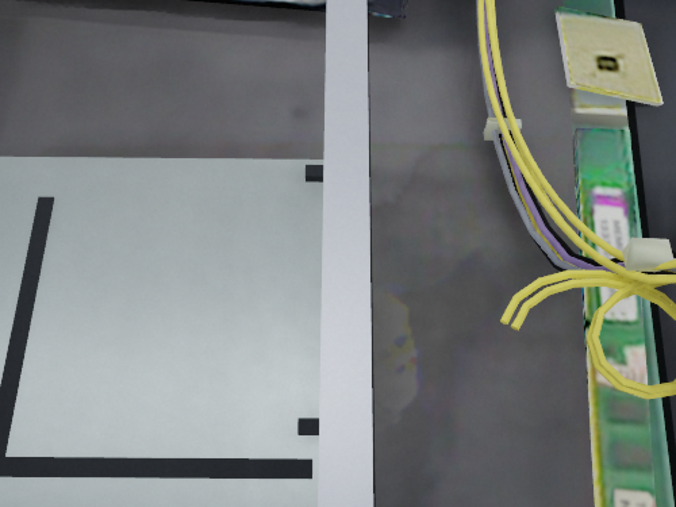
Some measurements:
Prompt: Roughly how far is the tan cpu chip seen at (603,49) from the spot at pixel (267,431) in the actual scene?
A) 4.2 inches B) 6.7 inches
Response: B

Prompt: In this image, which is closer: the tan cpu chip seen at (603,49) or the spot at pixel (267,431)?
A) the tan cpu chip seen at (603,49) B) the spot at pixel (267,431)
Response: B

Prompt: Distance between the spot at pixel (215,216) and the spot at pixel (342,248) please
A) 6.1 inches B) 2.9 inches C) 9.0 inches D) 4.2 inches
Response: D

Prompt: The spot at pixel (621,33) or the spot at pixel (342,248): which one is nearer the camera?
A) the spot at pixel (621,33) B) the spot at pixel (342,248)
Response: B

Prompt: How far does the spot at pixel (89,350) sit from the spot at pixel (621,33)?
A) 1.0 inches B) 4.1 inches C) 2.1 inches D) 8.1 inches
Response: D

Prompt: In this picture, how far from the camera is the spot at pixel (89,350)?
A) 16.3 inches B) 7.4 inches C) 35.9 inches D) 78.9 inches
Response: B

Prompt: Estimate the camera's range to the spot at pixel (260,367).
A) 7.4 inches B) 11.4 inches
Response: A

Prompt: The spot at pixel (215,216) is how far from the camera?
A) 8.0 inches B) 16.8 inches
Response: A

